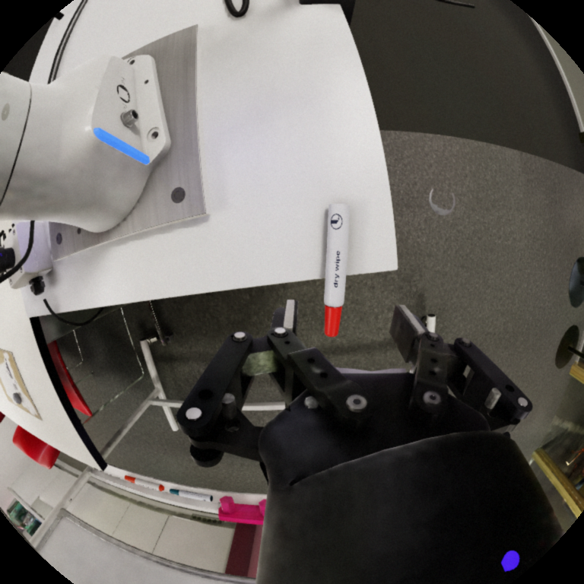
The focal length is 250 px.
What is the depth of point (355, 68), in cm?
18.2
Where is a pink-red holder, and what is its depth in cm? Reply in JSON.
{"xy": [229, 512], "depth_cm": 41.9}
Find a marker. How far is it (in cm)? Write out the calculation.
Position in the image: (338, 224)
Edge pixels: (334, 307), (339, 203)
Span in the image = sqrt((339 - 334)^2 + (307 - 203)^2) = 104 px
Real span ≈ 9.0 cm
Distance = focal length * real span / span in the image = 250 * 9.0 / 104 = 21.6 cm
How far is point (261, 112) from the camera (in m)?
0.201
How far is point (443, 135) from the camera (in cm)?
81.5
